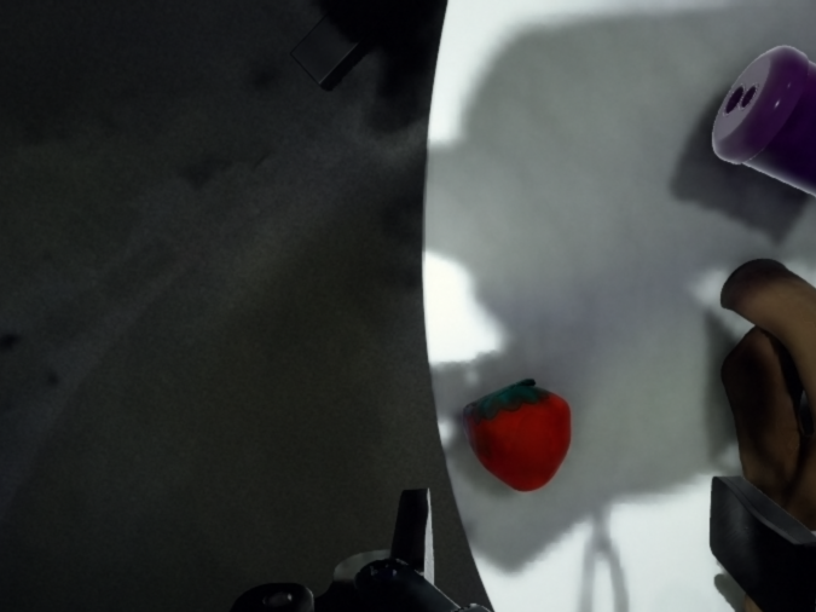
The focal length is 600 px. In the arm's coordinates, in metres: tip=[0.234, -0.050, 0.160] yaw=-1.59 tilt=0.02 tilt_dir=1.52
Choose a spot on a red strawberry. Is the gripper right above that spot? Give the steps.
Red strawberry: at (520, 423)
Going straight down, the gripper lands at: (521, 399)
Gap right in the picture ≈ -0.002 m
Gap up in the picture ≈ -0.008 m
Picture right, in the arm's axes = (cos(yaw), sin(yaw)) = (cos(-1.59), sin(-1.59)) = (-0.019, -1.000)
Picture up, in the arm's axes = (-sin(yaw), cos(yaw)) = (1.000, -0.019)
Move = gap right × picture right + gap up × picture up = -0.002 × (-0.019, -1.000) + (-0.008) × (1.000, -0.019) = (-0.008, 0.002) m
New position = tip + move = (0.234, -0.050) + (-0.008, 0.002) = (0.226, -0.048) m
Distance to move = √((-0.008)² + 0.002²) = 0.008 m
Lined up (within 0.02 m)? 0.008 < 0.02, so yes
